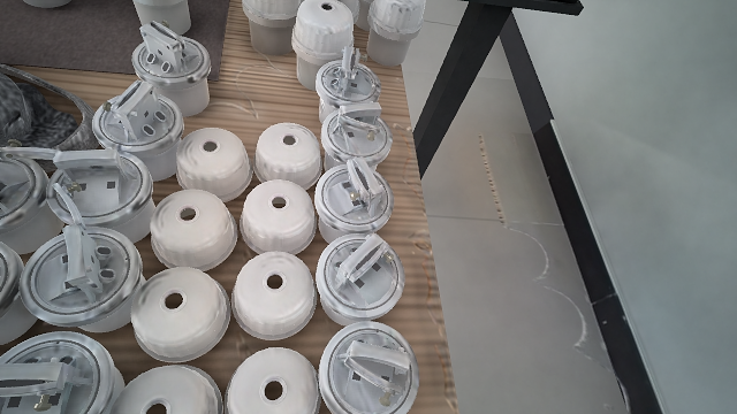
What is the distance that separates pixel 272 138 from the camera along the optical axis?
26.4cm

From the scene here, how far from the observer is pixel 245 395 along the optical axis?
0.602 feet

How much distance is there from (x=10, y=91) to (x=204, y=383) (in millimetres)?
216

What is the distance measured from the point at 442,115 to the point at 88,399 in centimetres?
62.2

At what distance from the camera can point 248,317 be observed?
0.21m

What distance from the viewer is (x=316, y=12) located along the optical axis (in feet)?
0.96

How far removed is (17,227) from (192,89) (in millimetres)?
135

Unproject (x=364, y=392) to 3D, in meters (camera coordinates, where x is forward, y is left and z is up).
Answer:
(0.185, 0.002, -0.087)

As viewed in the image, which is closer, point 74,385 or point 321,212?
point 74,385

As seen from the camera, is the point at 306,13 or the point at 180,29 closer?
the point at 306,13

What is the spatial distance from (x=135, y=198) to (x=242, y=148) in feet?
0.23

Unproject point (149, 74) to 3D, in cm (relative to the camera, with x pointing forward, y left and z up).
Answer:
(26.3, 14.7, 8.9)

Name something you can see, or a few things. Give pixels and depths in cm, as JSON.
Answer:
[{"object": "loose cap", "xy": [217, 159], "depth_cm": 24.7}]

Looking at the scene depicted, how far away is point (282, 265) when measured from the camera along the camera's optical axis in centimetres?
21.9

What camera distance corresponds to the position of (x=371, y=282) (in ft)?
0.70

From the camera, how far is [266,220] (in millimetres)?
233

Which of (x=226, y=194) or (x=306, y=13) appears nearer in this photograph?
(x=226, y=194)

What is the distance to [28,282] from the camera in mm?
183
